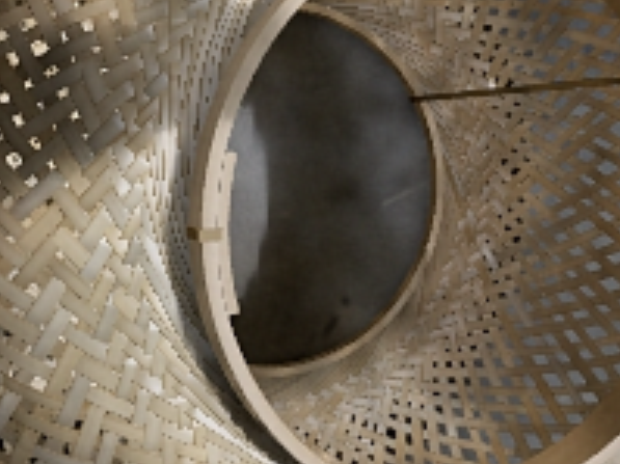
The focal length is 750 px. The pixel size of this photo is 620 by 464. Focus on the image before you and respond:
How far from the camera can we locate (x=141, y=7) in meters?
0.25

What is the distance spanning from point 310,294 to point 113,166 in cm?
25.7

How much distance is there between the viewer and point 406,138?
0.51 metres

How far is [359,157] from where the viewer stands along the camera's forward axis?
49.5cm

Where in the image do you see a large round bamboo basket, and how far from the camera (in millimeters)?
[144, 54], 248 millimeters

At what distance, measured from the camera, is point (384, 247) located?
0.51 metres

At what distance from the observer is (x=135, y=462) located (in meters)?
0.27

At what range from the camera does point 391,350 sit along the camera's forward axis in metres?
0.52

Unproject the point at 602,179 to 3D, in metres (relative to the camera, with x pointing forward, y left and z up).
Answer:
(0.533, -0.180, 0.036)

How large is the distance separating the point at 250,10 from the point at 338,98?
22.3cm

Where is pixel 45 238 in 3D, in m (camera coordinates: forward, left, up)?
(0.243, 0.090, -0.002)

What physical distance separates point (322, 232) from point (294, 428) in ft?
0.41

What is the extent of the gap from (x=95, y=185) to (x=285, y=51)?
24.5 cm

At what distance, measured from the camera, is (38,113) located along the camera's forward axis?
0.24 m

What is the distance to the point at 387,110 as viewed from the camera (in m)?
0.50
